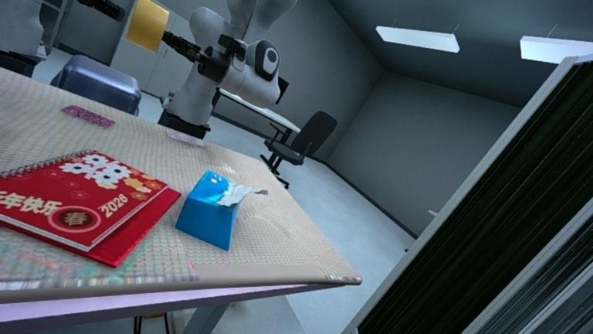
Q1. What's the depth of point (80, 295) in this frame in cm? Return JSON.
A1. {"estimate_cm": 25.0}

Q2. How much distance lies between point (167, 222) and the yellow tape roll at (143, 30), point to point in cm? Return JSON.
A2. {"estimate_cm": 35.7}

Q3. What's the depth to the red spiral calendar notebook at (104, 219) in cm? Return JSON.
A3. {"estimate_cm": 31.9}

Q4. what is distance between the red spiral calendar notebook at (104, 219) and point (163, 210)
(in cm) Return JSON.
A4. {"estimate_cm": 9.2}

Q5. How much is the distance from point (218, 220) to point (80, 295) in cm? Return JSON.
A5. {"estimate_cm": 18.7}

